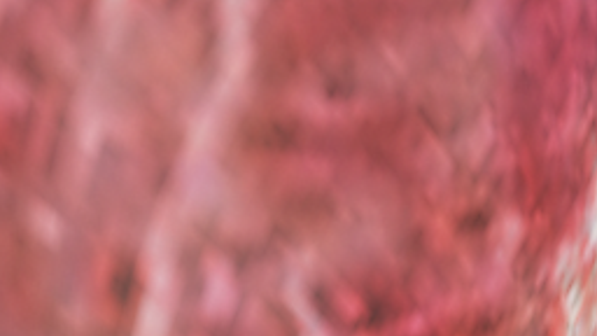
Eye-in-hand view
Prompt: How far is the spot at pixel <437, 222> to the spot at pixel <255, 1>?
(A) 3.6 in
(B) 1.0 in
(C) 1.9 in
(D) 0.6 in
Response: (B) 1.0 in

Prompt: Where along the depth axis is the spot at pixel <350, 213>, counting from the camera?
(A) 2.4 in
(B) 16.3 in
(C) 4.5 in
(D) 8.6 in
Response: (C) 4.5 in

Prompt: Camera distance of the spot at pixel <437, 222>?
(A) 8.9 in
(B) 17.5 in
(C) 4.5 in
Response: (C) 4.5 in

